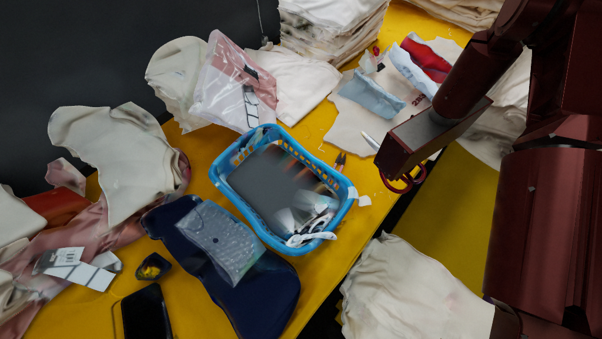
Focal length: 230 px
From the viewpoint of this photo, the bubble wrap bag located at [236, 247] is 44.5 cm away.
Judging by eye, the navy garment located at [253, 305] is 41.0 cm from the camera.
In this image, the depth of the clear bag located at [234, 99] is roughly 55.9 cm.
From the lens, the blue plastic basket located at [276, 133] is about 56.9 cm away.
